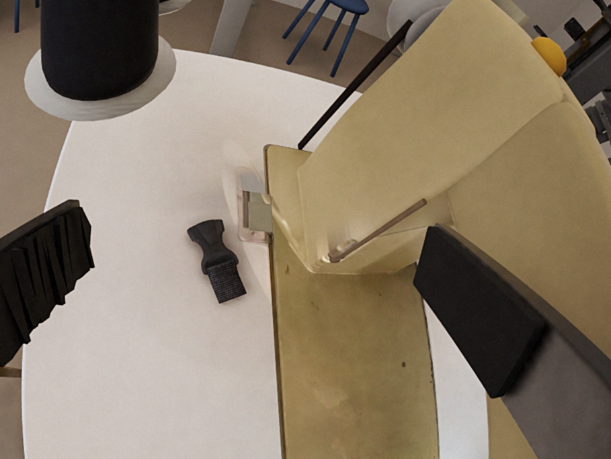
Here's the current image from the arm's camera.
(1) How far is the black buckle from the end of the gripper fingers?
Solution: 184mm
(2) pointing at point (144, 420): required horizontal and vertical move
Solution: left 88mm / down 166mm
(3) What's the approach-axis offset to point (577, 220) from the fingertips?
Solution: 8mm
(4) In the image from the wrist camera, what shift lines the gripper up on point (465, 406)?
Solution: right 230mm / down 263mm
(5) Point (577, 220), relative to the gripper: left side or right side?
Solution: right
(6) How far ahead, along the approach direction, is point (465, 406) from the gripper fingers?
Solution: 114mm
(7) Would the gripper still be short of point (144, 420) after advancing 100mm in the direction it points? Reply YES or NO.
Solution: NO
